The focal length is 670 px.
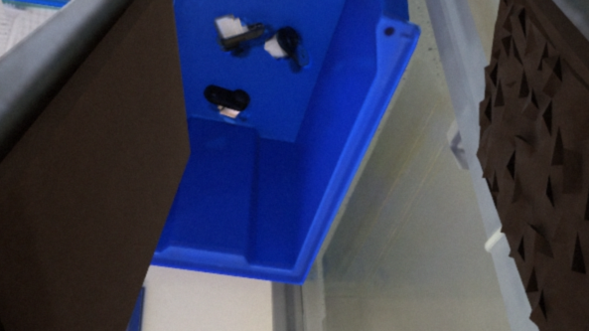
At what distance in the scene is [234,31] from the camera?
690mm

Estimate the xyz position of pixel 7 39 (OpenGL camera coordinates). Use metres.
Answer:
(-0.309, 0.136, -0.720)

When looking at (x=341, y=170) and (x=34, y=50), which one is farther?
(x=341, y=170)

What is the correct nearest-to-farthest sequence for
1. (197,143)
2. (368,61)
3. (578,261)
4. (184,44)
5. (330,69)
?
(578,261), (368,61), (330,69), (184,44), (197,143)

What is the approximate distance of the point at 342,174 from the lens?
58.2cm

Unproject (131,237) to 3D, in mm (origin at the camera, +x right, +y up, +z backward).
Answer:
(-16, -7, -65)

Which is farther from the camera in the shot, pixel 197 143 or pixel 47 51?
pixel 197 143

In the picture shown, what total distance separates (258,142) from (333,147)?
0.693 feet

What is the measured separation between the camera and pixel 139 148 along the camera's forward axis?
0.07 m

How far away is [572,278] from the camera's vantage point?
0.177 feet

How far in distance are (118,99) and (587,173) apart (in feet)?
0.13

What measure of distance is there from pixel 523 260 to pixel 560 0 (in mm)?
26

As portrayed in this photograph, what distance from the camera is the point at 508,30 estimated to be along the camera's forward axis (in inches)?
2.91

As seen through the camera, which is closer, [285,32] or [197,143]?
[285,32]

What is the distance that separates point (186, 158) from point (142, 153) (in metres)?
0.02

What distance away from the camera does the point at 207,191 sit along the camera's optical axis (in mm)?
730

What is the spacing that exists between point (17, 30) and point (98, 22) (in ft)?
2.35

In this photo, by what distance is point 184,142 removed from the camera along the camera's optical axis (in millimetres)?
87

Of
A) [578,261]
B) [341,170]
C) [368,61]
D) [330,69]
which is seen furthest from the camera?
[330,69]

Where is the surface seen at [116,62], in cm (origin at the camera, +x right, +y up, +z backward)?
(-1.6, 0.9, -6.0)

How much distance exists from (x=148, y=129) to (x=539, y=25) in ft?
0.13

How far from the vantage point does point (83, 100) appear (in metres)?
0.05

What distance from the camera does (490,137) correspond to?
0.266ft
